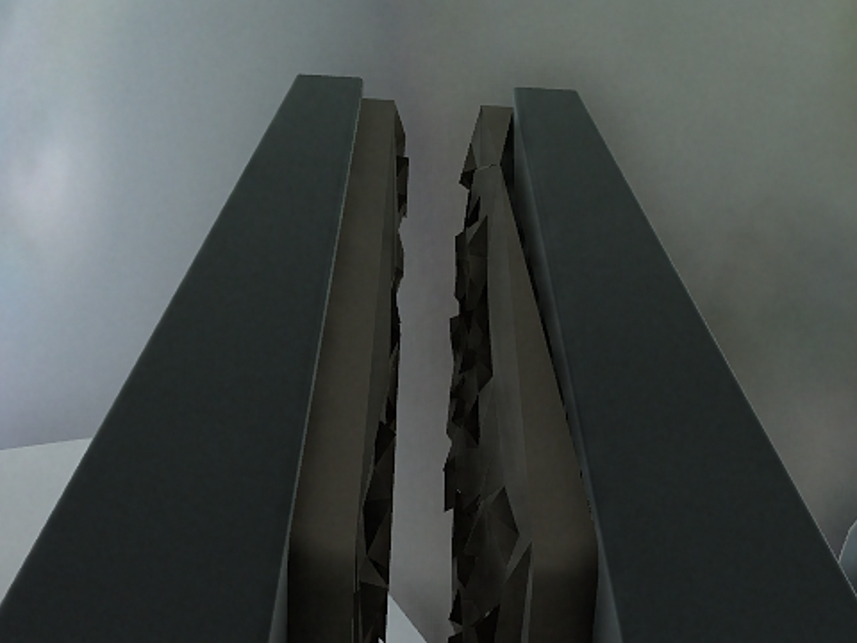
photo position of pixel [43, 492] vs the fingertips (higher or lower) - Lower
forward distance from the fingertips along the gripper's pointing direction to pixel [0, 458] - 24 mm
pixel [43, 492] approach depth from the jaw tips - 14 mm
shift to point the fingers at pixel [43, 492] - Left by 33 mm, down by 26 mm
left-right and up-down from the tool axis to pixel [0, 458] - Left by 40 mm, down by 29 mm
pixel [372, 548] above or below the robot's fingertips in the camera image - Below
